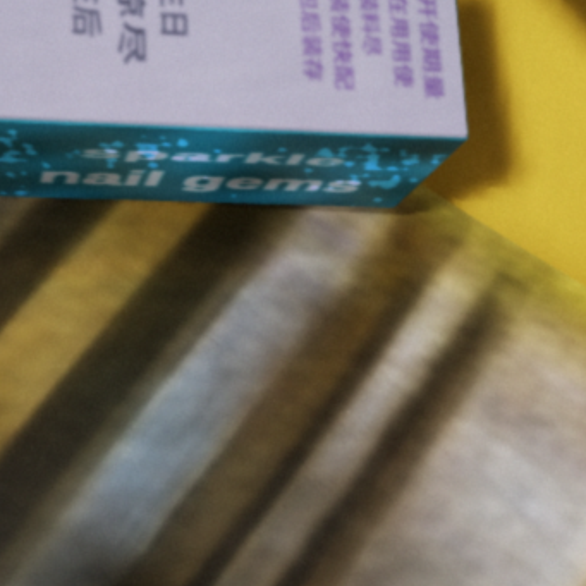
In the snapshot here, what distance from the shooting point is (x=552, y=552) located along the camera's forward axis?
0.202m

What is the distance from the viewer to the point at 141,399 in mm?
197

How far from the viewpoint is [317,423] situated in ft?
0.660

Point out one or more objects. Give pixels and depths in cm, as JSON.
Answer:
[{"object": "teal box", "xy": [368, 62], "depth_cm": 18.9}]

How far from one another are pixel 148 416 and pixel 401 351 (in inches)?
1.48

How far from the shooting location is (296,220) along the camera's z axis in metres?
0.217

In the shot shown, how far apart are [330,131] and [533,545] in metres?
0.062

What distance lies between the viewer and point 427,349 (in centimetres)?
21.2

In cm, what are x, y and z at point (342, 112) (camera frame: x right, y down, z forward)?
(0.6, -2.3, 18.7)

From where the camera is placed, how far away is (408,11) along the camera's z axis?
0.632ft

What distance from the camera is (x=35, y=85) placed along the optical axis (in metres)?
0.177

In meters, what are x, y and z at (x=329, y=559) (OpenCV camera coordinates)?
(0.005, 0.034, 0.195)

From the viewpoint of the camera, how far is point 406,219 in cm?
22.5

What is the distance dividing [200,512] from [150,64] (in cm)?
5.8
